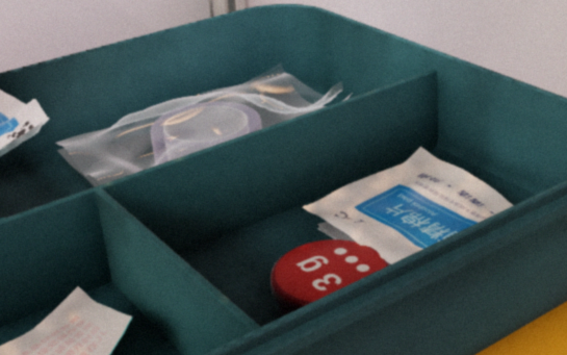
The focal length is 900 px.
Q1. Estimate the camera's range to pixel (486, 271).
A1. 7.0 inches or so.

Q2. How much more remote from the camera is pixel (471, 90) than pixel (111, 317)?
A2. I'd say 2.3 inches.

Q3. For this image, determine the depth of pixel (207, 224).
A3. Approximately 9.1 inches.

